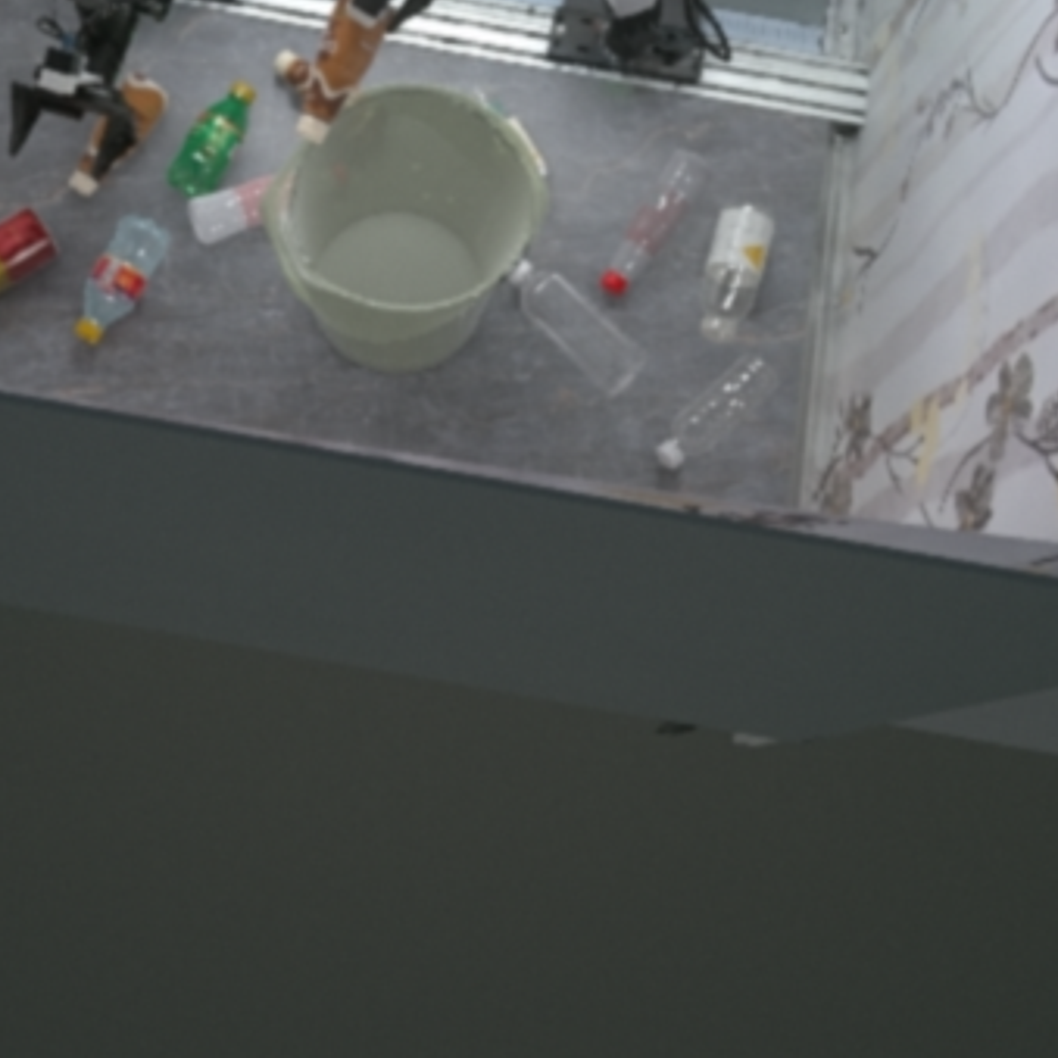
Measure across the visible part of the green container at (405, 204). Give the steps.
True span ≈ 29.5 cm
Edge pixels: (309, 302), (498, 112)
Span in the image = sqrt((498 - 309)^2 + (302 - 112)^2) = 268 px
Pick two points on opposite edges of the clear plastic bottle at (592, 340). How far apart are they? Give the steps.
True span ≈ 18.2 cm
Edge pixels: (526, 274), (631, 380)
Span in the image = sqrt((631 - 526)^2 + (380 - 274)^2) = 149 px
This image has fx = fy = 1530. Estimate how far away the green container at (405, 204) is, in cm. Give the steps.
Depth = focal length * true span / span in the image = 1530 * 29.5 / 268 = 168.4 cm
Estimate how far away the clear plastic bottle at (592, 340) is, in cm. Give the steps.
Depth = focal length * true span / span in the image = 1530 * 18.2 / 149 = 186.9 cm
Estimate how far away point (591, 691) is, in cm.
167.4
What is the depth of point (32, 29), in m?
1.97
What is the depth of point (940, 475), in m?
1.48
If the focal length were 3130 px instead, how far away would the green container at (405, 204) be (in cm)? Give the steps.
Depth = focal length * true span / span in the image = 3130 * 29.5 / 268 = 344.5 cm
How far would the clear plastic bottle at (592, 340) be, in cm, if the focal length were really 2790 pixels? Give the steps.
Depth = focal length * true span / span in the image = 2790 * 18.2 / 149 = 340.8 cm
